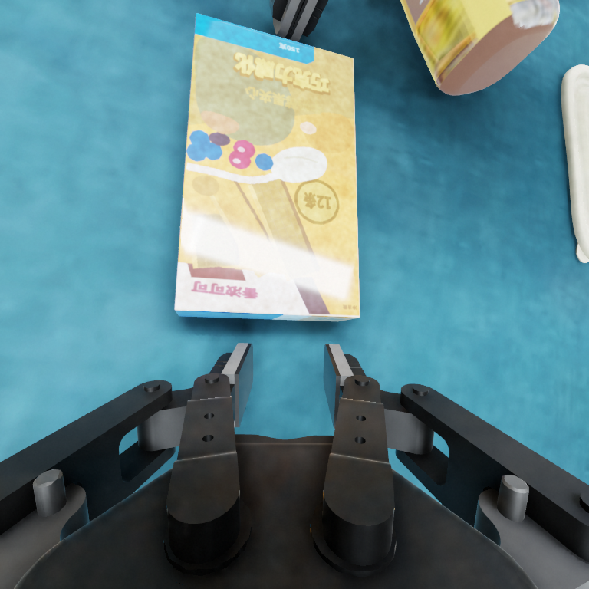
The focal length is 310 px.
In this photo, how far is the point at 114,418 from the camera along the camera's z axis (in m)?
0.087

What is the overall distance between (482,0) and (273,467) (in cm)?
26.3

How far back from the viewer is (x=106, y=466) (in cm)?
8.2

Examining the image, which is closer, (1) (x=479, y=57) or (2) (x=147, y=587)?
(2) (x=147, y=587)

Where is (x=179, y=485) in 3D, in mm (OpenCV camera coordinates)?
(-20, 33, 55)

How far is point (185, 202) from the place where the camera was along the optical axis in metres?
0.142

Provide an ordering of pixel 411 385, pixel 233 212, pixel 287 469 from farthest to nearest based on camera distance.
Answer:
pixel 233 212 > pixel 411 385 > pixel 287 469

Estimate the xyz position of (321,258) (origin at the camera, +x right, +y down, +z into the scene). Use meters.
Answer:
(0.014, -0.018, 0.156)

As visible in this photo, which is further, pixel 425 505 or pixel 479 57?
pixel 479 57

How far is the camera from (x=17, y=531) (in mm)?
62

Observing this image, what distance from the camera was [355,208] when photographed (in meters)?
0.166

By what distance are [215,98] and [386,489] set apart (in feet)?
0.564

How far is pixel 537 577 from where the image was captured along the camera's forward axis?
55 millimetres

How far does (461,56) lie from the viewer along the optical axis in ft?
0.660

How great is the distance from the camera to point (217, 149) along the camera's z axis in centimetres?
15.0

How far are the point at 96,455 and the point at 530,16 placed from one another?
11.41 inches

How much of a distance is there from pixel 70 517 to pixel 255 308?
92 mm
